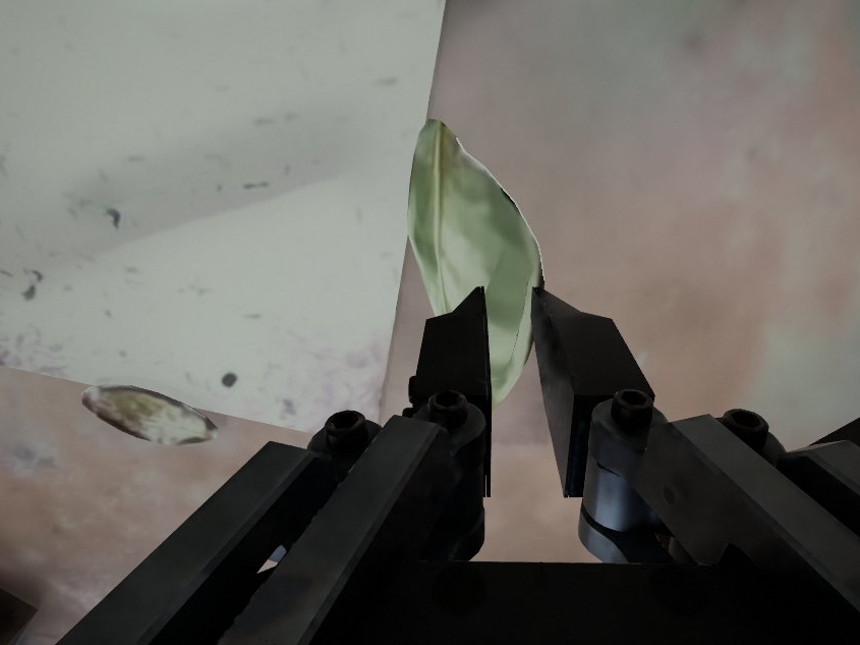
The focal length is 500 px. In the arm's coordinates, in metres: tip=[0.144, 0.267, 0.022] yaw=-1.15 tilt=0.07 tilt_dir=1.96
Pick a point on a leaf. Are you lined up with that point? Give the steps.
Leaf: at (121, 411)
Spot straight below the gripper: (507, 225)
Error right in the picture ≈ -0.183 m
Error up in the picture ≈ -0.093 m
Picture right, in the arm's axes = (cos(yaw), sin(yaw)) = (cos(-1.15), sin(-1.15)) = (0.408, -0.913)
Picture up, in the arm's axes = (-sin(yaw), cos(yaw)) = (0.913, 0.408)
Move = error right × picture right + error up × picture up = -0.183 × (0.408, -0.913) + (-0.093) × (0.913, 0.408) = (-0.160, 0.129) m
New position = tip + move = (0.144, 0.267) + (-0.160, 0.129) = (-0.016, 0.396) m
Length of the move = √((-0.160)² + 0.129²) = 0.206 m
Lined up (within 0.02 m)? 0.206 ≥ 0.02, so no
